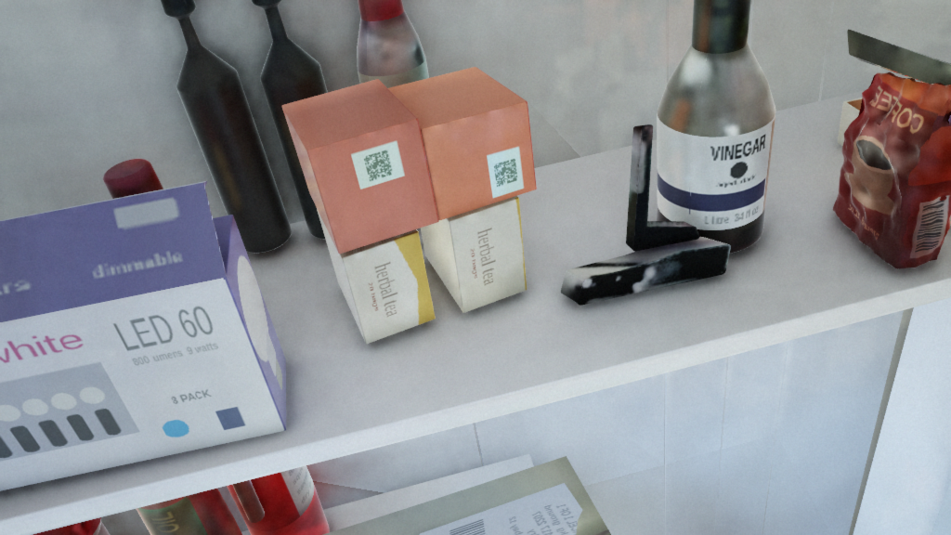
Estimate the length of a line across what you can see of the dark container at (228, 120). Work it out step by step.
Real size ≈ 4.9 cm
Opposite edges: (194, 132), (251, 112)
Size in the image = √((251 − 194)² + (132 − 112)²) = 60 px
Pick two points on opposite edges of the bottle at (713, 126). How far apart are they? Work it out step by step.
Real size ≈ 8.3 cm
Opposite edges: (656, 126), (774, 127)
Size in the image = √((774 − 656)² + (127 − 126)²) = 118 px
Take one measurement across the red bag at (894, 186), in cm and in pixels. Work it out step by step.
Real size ≈ 15.2 cm
Opposite edges: (888, 263), (905, 48)
Size in the image = √((905 − 888)² + (263 − 48)²) = 216 px
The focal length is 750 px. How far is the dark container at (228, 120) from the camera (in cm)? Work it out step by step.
Distance from the camera = focal length × real size ÷ size in the image = 750 × 4.9 ÷ 60 = 61.3 cm
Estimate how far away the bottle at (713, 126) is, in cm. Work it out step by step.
Distance from the camera = focal length × real size ÷ size in the image = 750 × 8.3 ÷ 118 = 52.8 cm
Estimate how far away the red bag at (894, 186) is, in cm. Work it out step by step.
Distance from the camera = focal length × real size ÷ size in the image = 750 × 15.2 ÷ 216 = 52.8 cm
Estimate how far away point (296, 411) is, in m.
0.528
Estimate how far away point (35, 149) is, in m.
0.649
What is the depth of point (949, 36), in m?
0.774
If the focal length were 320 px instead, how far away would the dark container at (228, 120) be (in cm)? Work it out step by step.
Distance from the camera = focal length × real size ÷ size in the image = 320 × 4.9 ÷ 60 = 26.1 cm
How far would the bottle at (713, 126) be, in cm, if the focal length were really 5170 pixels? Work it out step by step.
Distance from the camera = focal length × real size ÷ size in the image = 5170 × 8.3 ÷ 118 = 363.7 cm
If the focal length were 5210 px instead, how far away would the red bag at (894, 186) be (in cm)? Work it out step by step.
Distance from the camera = focal length × real size ÷ size in the image = 5210 × 15.2 ÷ 216 = 366.6 cm
